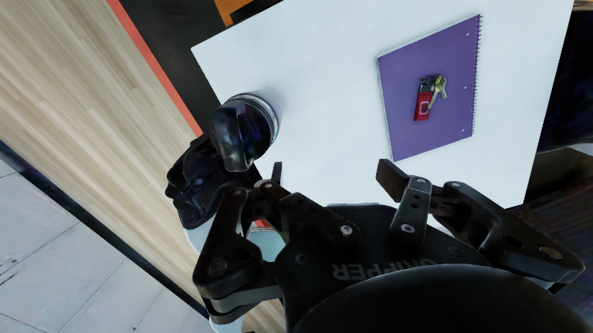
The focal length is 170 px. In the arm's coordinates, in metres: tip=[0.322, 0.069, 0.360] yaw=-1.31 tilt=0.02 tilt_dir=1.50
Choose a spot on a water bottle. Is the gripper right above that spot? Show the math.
Water bottle: at (271, 109)
Spot straight below the gripper: (306, 113)
Offset right in the picture ≈ -0.061 m
Offset up in the picture ≈ 0.040 m
Picture right, in the arm's axes = (cos(yaw), sin(yaw)) = (cos(-1.31), sin(-1.31)) = (0.258, -0.966)
Picture up, in the arm's axes = (-sin(yaw), cos(yaw)) = (0.966, 0.258)
Move = offset right · picture right + offset up · picture up = -0.061 · (0.258, -0.966) + 0.040 · (0.966, 0.258) = (0.023, 0.069) m
Goal = tip + move = (0.322, 0.069) + (0.023, 0.069) = (0.345, 0.138) m
Length of the move = √(0.023² + 0.069²) = 0.073 m
Lined up (within 0.02 m)? 0.073 ≥ 0.02, so no
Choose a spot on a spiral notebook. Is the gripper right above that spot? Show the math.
Spiral notebook: at (421, 56)
Spot straight below the gripper: (306, 113)
Offset right in the picture ≈ 0.245 m
Offset up in the picture ≈ 0.115 m
Picture right, in the arm's axes = (cos(yaw), sin(yaw)) = (cos(-1.31), sin(-1.31)) = (0.258, -0.966)
Picture up, in the arm's axes = (-sin(yaw), cos(yaw)) = (0.966, 0.258)
Move = offset right · picture right + offset up · picture up = 0.245 · (0.258, -0.966) + 0.115 · (0.966, 0.258) = (0.174, -0.207) m
Goal = tip + move = (0.322, 0.069) + (0.174, -0.207) = (0.496, -0.138) m
Length of the move = √(0.174² + (-0.207)²) = 0.270 m
Lined up (within 0.02 m)? 0.270 ≥ 0.02, so no
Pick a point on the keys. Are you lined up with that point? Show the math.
Keys: at (440, 83)
Spot straight below the gripper: (306, 113)
Offset right in the picture ≈ 0.300 m
Offset up in the picture ≈ 0.062 m
Picture right, in the arm's axes = (cos(yaw), sin(yaw)) = (cos(-1.31), sin(-1.31)) = (0.258, -0.966)
Picture up, in the arm's axes = (-sin(yaw), cos(yaw)) = (0.966, 0.258)
Move = offset right · picture right + offset up · picture up = 0.300 · (0.258, -0.966) + 0.062 · (0.966, 0.258) = (0.137, -0.274) m
Goal = tip + move = (0.322, 0.069) + (0.137, -0.274) = (0.459, -0.205) m
Length of the move = √(0.137² + (-0.274)²) = 0.306 m
Lined up (within 0.02 m)? 0.306 ≥ 0.02, so no
